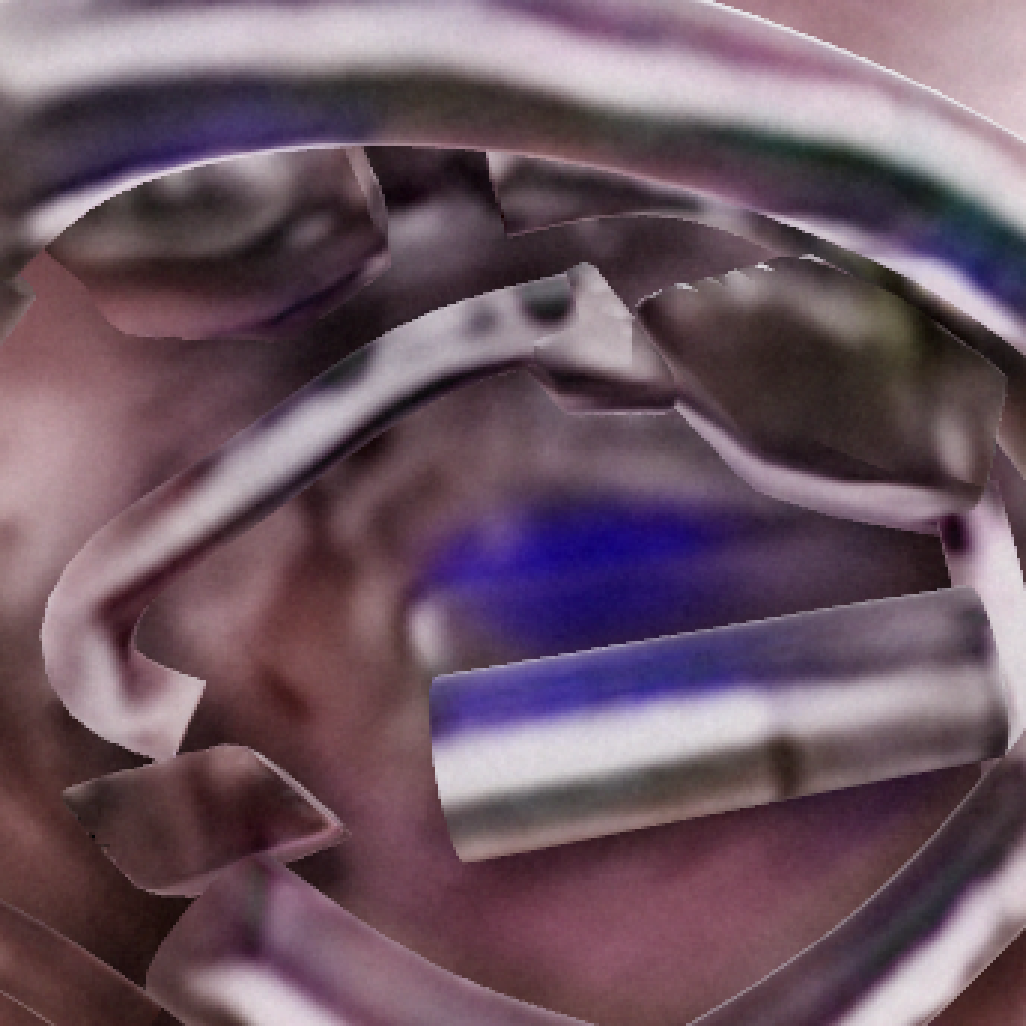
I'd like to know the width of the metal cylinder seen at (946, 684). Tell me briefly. The metal cylinder seen at (946, 684): about 1.0 inches.
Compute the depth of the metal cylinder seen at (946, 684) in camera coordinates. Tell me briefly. Approximately 8.3 inches.
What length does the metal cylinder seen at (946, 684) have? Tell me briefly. Roughly 2.9 inches at its longest.
